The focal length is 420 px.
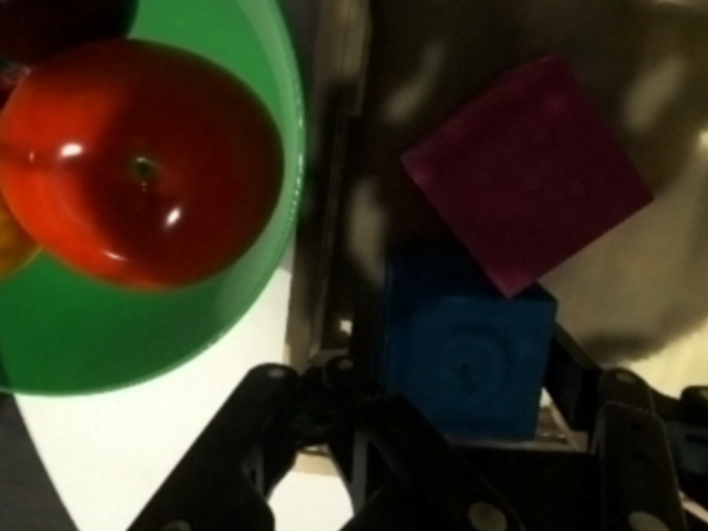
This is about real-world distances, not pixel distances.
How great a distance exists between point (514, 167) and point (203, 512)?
0.380 feet

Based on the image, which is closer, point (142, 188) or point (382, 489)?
point (382, 489)

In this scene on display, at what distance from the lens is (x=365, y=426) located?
9.4 centimetres

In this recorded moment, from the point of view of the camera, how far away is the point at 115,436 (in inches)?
9.20

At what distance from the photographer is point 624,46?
0.505ft

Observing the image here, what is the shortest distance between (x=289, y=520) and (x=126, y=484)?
0.092 meters

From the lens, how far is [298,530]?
247 mm

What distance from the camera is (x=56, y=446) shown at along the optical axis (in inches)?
9.37

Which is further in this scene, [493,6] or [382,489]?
[493,6]

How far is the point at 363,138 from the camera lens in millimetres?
171

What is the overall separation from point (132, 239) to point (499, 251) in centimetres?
10.7

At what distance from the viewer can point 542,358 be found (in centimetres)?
14.1

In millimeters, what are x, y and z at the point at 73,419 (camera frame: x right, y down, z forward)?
(-147, 80, 232)

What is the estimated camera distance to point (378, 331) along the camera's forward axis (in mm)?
199

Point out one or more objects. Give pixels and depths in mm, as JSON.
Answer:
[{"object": "red fruit", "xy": [147, 121], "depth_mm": 101}, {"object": "pink block", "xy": [523, 190], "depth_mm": 127}]

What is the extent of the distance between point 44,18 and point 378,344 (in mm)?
165

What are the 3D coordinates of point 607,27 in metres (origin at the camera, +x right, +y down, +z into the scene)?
(0.098, -0.092, 0.152)

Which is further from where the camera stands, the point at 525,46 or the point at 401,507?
the point at 525,46
